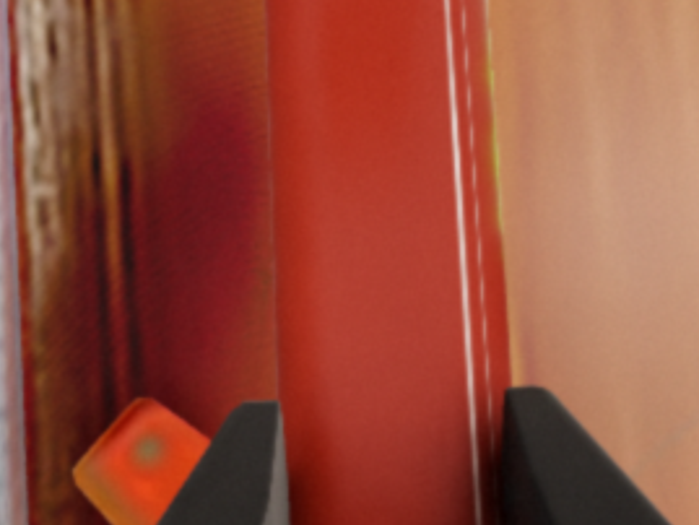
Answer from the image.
1. Estimate depth: the point at [432, 53].
12.4 cm
2. Give me the range from the camera to the point at [281, 45].
12.5 cm
3. What's the distance from my viewpoint to the point at [437, 458]?
11.8 cm
4. If you stretched a string from the point at [341, 320] straight to the point at [281, 45], how long would it be?
2.2 cm
5. How much distance separates the camera from the point at [450, 232]?
12.1 cm
6. How far does the camera sit from the point at [341, 320]?
12.0 cm
7. I'm wondering how far the point at [437, 458] is from the point at [450, 232].
1.7 cm
8. What's the camera's distance to the point at [430, 118]?
12.3 cm
